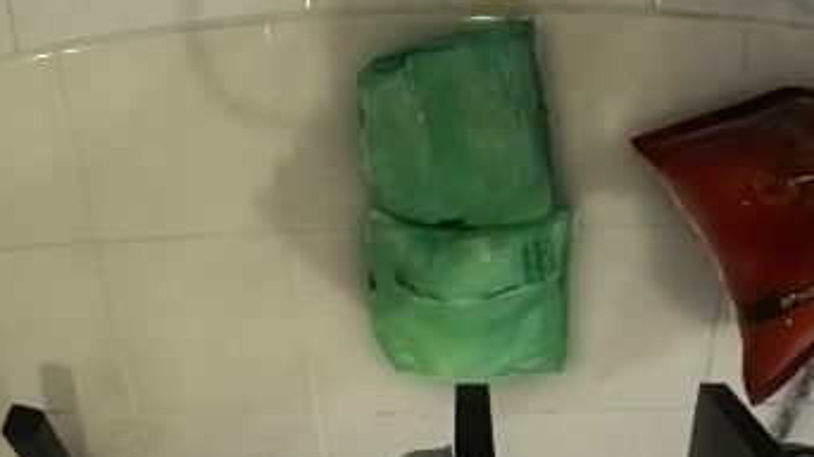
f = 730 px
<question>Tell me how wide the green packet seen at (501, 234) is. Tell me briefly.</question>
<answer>Best guess: 3.3 inches.</answer>
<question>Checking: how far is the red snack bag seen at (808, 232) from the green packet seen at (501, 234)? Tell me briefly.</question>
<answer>The distance is about 5.5 inches.</answer>
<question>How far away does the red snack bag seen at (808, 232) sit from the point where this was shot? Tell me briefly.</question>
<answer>The red snack bag seen at (808, 232) sits about 10.8 inches away.</answer>
